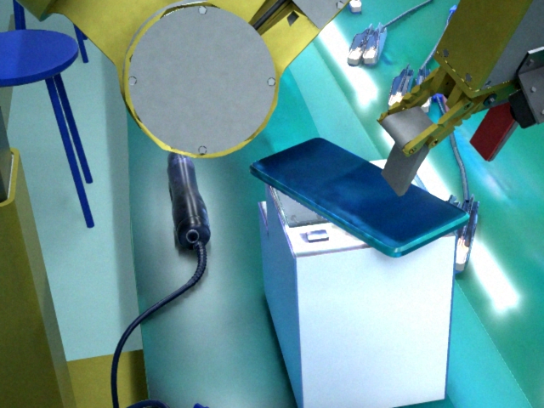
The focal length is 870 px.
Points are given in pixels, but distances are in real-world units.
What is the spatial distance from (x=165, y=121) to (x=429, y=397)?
1.410ft

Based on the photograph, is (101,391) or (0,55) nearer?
(101,391)

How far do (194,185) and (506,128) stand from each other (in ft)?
1.470

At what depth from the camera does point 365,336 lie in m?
0.692

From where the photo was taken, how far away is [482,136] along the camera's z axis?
2.171 ft

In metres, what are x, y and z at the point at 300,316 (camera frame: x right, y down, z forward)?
(0.022, 0.087, 0.669)

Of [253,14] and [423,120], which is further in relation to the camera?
[423,120]

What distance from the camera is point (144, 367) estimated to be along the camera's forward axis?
1.510 metres

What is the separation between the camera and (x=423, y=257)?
661 mm

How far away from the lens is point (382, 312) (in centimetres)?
68.2

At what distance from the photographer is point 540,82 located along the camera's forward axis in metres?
0.550

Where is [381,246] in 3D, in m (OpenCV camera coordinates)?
(0.080, 0.031, 0.636)

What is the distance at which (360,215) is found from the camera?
66.8 centimetres

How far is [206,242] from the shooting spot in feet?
3.061

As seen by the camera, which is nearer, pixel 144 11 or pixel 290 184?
pixel 144 11

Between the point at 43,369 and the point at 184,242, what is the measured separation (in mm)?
328

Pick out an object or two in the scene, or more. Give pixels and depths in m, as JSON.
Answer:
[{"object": "cable connector", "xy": [371, 40], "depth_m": 1.394}, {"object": "dark smartphone", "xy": [384, 225], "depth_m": 0.655}]

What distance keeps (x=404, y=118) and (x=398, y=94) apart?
661 millimetres
